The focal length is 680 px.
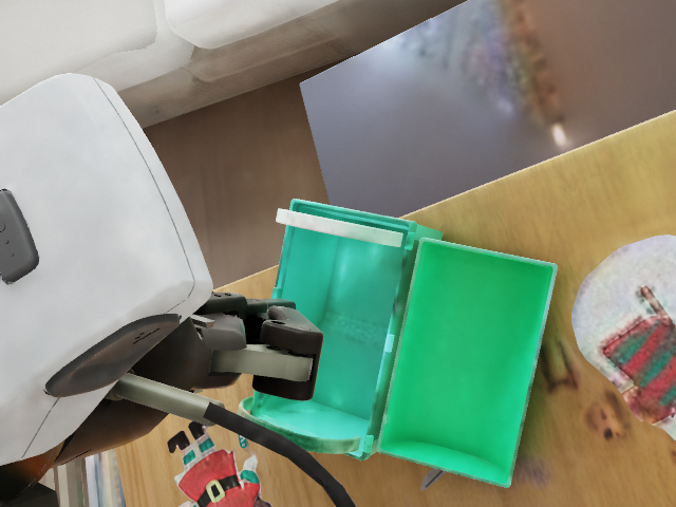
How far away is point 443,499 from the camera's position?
431 millimetres

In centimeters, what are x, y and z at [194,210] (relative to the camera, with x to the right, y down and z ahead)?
(-37.0, -11.0, 176.5)

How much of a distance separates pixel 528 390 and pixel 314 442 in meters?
0.120

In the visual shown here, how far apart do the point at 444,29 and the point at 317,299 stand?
2.184 feet

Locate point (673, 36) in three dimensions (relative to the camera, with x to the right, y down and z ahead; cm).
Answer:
(42.0, -27.2, 85.5)

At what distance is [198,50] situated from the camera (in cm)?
143.6

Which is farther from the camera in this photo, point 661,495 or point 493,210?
point 493,210

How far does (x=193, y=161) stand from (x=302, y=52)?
18.81 inches

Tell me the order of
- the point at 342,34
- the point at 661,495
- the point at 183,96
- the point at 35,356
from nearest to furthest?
the point at 35,356 → the point at 661,495 → the point at 342,34 → the point at 183,96

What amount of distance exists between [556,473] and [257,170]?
1.360 metres

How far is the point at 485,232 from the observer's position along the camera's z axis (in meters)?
0.427

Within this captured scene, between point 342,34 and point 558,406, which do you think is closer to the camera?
point 558,406

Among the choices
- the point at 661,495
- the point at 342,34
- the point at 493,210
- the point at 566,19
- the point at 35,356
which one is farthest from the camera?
the point at 342,34

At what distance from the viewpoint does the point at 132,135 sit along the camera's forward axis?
16.1 cm

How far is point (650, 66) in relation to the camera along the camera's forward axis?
866mm

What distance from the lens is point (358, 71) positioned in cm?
106.2

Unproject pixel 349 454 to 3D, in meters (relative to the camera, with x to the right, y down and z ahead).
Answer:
(0.006, 0.116, 0.395)

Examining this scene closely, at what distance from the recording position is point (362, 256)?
1.518ft

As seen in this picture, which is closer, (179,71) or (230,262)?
(179,71)

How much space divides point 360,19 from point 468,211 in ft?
3.299

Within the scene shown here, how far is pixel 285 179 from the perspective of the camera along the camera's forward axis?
163.6cm

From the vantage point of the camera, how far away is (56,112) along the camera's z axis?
0.157 m

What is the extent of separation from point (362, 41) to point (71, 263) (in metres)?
1.372
